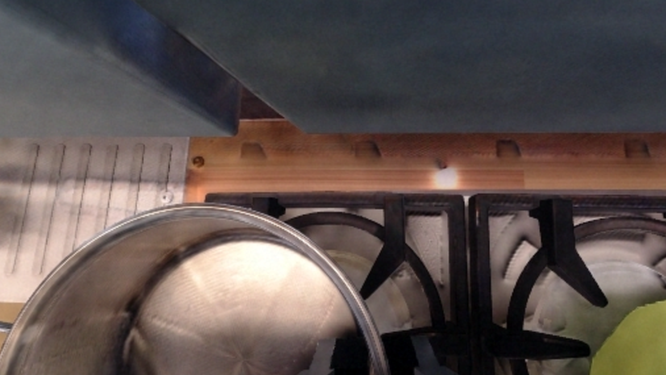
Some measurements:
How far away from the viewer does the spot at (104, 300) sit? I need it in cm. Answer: 9.3
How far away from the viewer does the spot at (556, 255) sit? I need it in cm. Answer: 10.8
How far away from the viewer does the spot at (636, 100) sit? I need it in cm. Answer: 7.1
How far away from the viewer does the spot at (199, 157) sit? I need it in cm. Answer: 18.4
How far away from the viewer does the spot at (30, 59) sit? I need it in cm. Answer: 7.3
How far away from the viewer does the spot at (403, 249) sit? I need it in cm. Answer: 12.1
